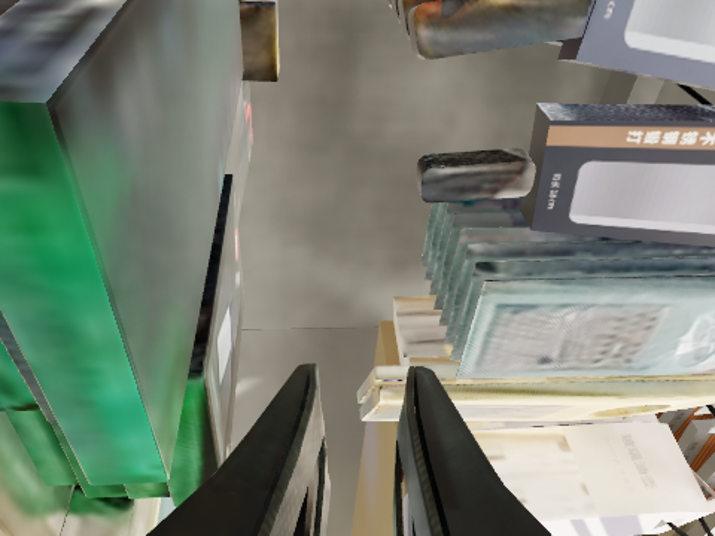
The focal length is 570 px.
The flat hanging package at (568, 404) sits 48 centimetres from the camera.
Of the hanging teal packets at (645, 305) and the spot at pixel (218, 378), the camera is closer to the spot at pixel (218, 378).
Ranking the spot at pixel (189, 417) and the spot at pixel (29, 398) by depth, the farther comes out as the spot at pixel (189, 417).
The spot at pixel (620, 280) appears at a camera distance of 38 centimetres.
